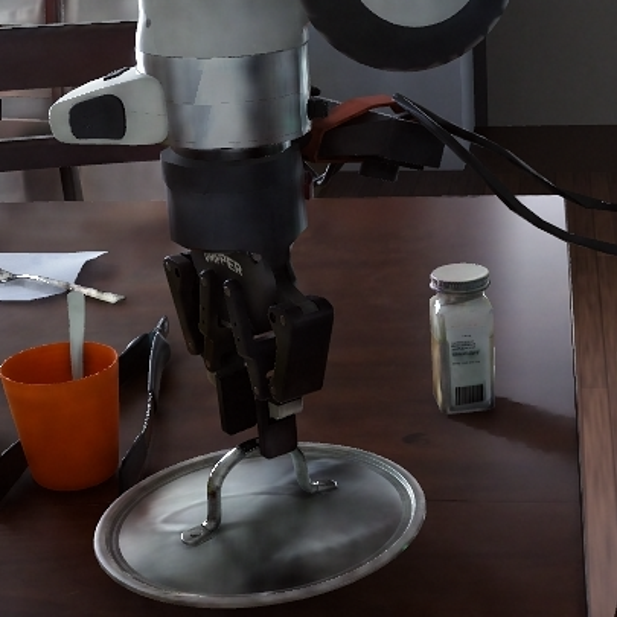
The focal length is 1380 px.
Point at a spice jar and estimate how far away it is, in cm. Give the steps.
Location: (473, 378)
Edge pixels: (460, 295), (465, 412)
Apparent span = √((465 − 460)² + (412 − 295)²) = 117 px
True span ≈ 9.0 cm
Depth = focal length × true span ÷ apparent span = 1380 × 9.0 ÷ 117 = 106.2 cm
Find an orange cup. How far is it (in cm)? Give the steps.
Location: (51, 410)
Edge pixels: (59, 343), (59, 490)
Apparent span = 490 − 343 = 147 px
True span ≈ 10.4 cm
Depth = focal length × true span ÷ apparent span = 1380 × 10.4 ÷ 147 = 97.6 cm
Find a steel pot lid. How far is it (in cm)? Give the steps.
Location: (348, 500)
Edge pixels: (108, 575), (410, 474)
Apparent span = √((410 − 108)² + (575 − 474)²) = 318 px
True span ≈ 19.2 cm
Depth = focal length × true span ÷ apparent span = 1380 × 19.2 ÷ 318 = 83.3 cm
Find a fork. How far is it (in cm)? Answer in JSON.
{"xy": [84, 290], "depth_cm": 130.3}
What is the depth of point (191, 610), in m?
0.794
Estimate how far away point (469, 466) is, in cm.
95.4
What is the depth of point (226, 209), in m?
0.712
